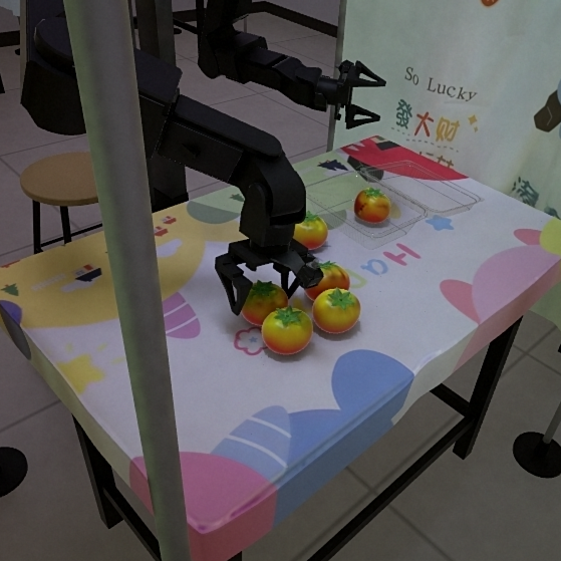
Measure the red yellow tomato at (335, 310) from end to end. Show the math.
Real size ≈ 7.2 cm
Edges: (315, 300), (357, 321)
Apparent size = sqrt((357 - 315)^2 + (321 - 300)^2) = 47 px
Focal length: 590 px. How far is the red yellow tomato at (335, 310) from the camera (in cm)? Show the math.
Distance from the camera = focal length * real size / apparent size = 590 * 7.2 / 47 = 90.4 cm
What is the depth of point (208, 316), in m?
0.914
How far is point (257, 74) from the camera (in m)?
1.352
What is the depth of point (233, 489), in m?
0.681
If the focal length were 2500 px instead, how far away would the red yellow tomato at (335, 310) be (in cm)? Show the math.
Distance from the camera = focal length * real size / apparent size = 2500 * 7.2 / 47 = 383.0 cm
